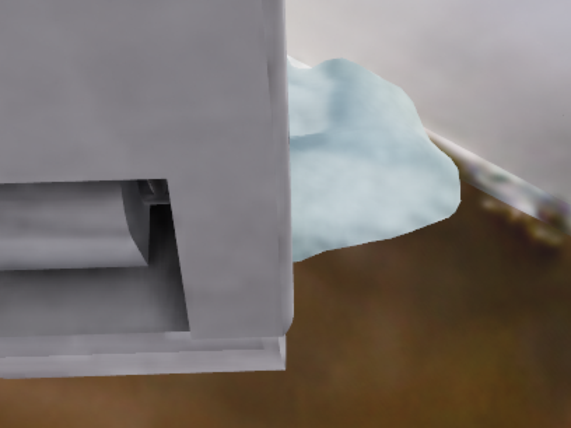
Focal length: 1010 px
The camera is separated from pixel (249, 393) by 62.4 cm.
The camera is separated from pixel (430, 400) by 70.7 cm.
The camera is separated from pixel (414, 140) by 14.4 cm.
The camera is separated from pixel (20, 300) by 8.5 cm.
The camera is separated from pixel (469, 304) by 76.4 cm.
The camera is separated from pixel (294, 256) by 13.3 cm.
